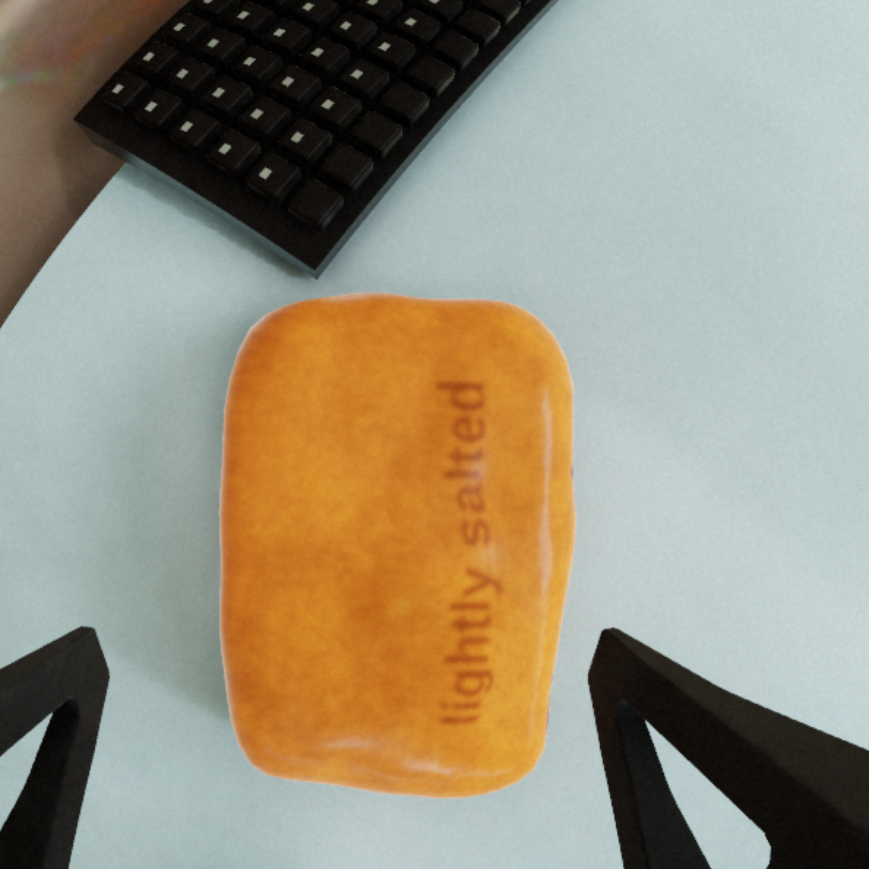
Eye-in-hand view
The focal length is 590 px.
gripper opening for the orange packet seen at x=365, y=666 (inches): 3.6
